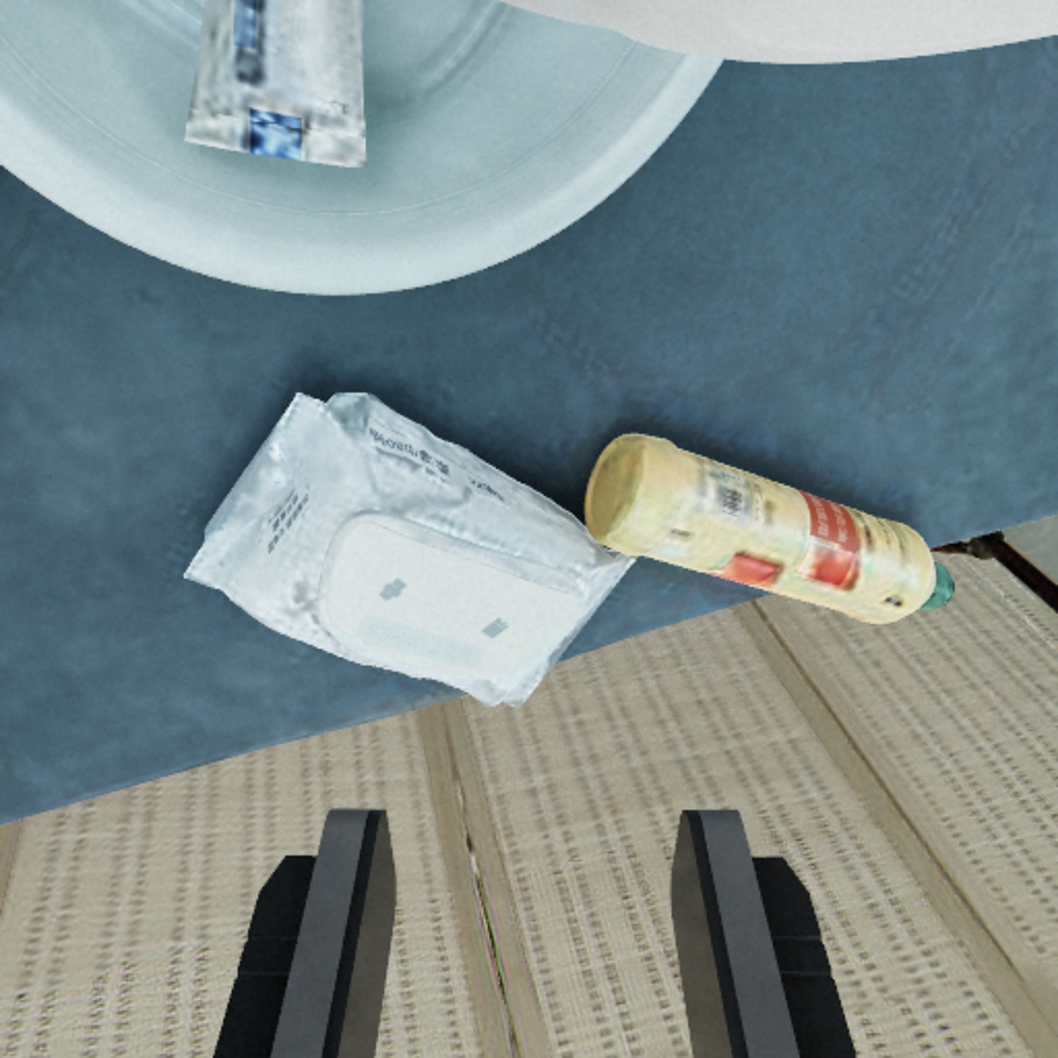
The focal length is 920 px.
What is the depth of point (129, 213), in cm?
26.8
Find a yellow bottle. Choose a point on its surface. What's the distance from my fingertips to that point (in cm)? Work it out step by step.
Where the fingertips would meet: pixel (534, 887), depth ≈ 11.7 cm
Yellow bottle: pixel (744, 519), depth ≈ 44.5 cm
Ahead = object depth - fingertip depth = 44.5 - 11.7 = 32.8 cm
Right of the fingertips ≈ 10.4 cm
Down from the fingertips ≈ -5.0 cm
Total distance = sqrt(ahead^2 + right^2 + down^2) = sqrt(32.8^2 + 10.4^2 + (-5.0)^2) = 34.8 cm
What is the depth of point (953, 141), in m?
0.418
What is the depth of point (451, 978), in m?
0.911
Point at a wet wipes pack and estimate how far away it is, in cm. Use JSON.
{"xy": [391, 550], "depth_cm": 38.8}
